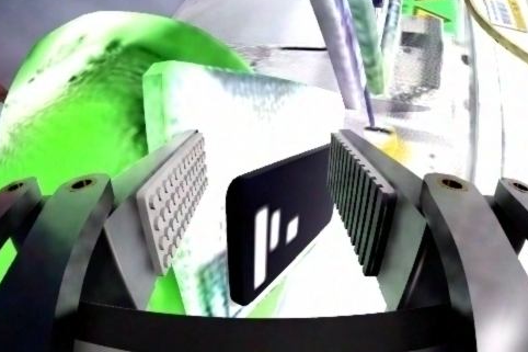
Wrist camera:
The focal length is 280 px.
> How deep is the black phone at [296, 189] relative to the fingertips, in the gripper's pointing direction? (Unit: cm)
Approx. 6 centimetres.
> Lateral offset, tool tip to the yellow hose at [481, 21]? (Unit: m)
Roughly 0.25 metres right for the yellow hose at [481, 21].
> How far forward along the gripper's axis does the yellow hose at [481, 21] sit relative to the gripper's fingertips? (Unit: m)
0.19 metres from the fingertips.
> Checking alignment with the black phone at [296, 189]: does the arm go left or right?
Right, that's it.
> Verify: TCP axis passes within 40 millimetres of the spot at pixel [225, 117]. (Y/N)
Y
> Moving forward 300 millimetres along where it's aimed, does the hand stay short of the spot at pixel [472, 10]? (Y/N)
N
